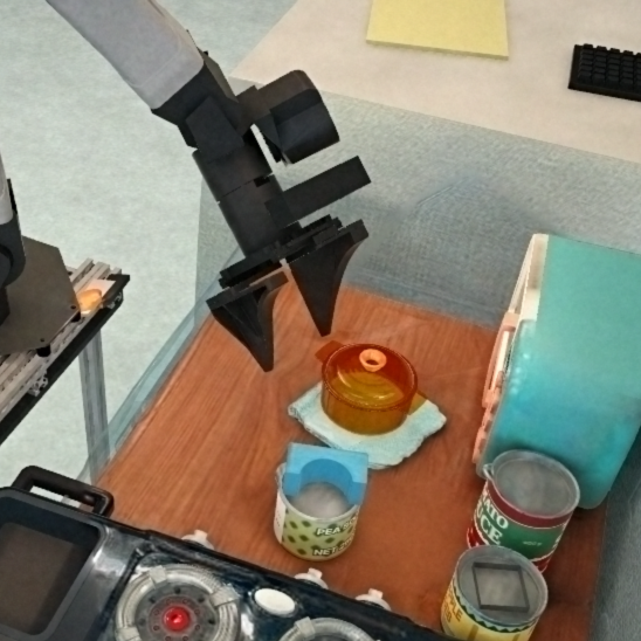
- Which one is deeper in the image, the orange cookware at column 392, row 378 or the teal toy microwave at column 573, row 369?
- The orange cookware.
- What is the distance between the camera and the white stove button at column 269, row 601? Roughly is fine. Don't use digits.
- Twenty-six inches.
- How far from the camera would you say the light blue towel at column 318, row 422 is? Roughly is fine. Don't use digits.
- Thirty-three inches.
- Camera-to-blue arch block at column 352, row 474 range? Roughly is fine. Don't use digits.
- Twenty-eight inches.
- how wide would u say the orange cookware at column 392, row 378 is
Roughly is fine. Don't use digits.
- Three inches.
